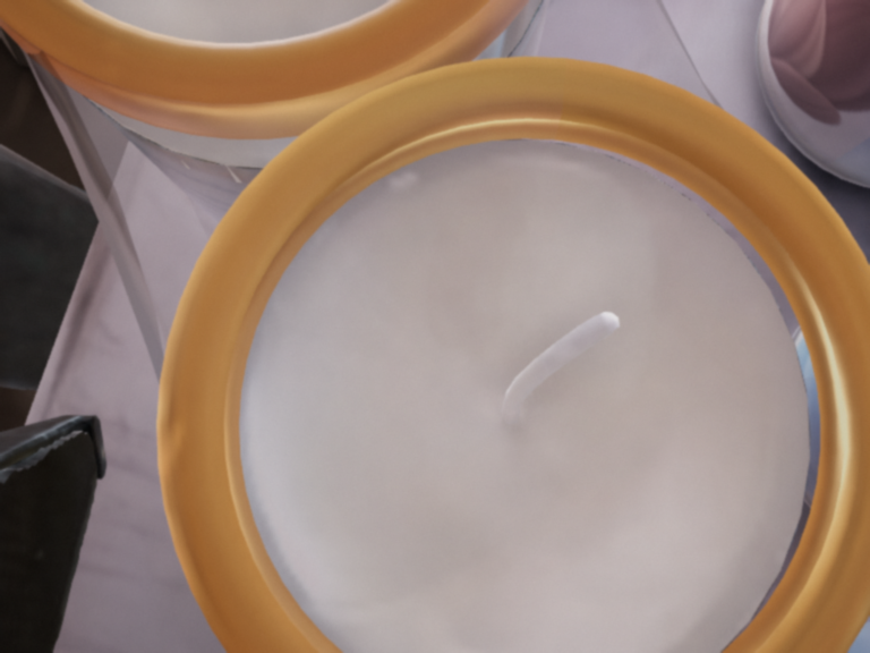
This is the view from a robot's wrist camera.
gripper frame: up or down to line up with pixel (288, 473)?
Down.
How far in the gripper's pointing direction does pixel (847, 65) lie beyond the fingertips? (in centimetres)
Roughly 11.2 centimetres.
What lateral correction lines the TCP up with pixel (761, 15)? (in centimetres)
6.5 centimetres right.
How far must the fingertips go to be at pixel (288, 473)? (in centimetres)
Roughly 2.8 centimetres.
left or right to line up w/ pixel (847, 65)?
Right.
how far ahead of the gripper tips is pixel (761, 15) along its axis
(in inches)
Roughly 6.3 inches.
